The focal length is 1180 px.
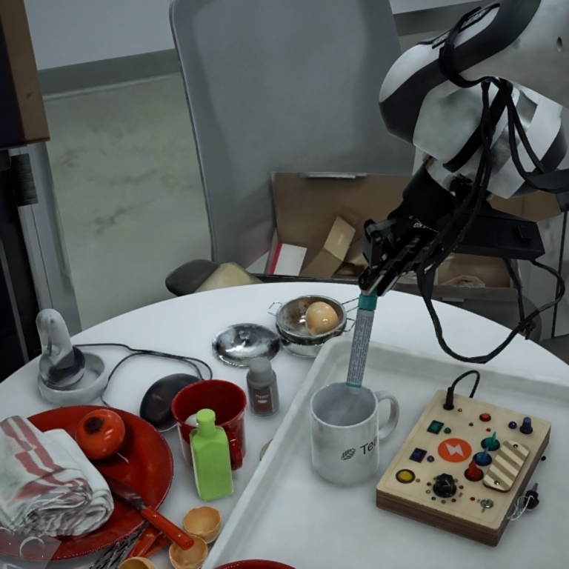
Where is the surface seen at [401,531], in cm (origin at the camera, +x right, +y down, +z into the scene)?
(13.4, 28.5, 135.5)

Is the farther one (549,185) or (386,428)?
(386,428)

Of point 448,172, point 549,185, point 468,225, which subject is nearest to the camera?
point 549,185

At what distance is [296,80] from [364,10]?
173mm

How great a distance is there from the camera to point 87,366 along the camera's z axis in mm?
1626

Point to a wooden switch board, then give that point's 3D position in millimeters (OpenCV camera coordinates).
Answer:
(483, 461), at (235, 210, 1391)

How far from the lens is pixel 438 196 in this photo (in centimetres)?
124.1

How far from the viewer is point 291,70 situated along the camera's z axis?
203.9 centimetres

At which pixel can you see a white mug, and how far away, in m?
(353, 459), 1.392 m

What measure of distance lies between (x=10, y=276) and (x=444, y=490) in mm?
946

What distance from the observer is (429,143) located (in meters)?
1.11

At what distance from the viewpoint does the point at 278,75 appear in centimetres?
202.4

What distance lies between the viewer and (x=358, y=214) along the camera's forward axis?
6.793 ft

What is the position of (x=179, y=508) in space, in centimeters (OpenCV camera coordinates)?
(-12.6, 26.8, 140.9)

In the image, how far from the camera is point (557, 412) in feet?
4.93

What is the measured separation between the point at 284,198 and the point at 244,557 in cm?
86.9

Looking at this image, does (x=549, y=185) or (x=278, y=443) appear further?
(x=278, y=443)

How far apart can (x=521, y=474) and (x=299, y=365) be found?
0.37 meters

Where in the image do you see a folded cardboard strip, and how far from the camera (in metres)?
[345, 234], 2.030 metres

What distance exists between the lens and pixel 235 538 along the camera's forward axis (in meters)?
1.34
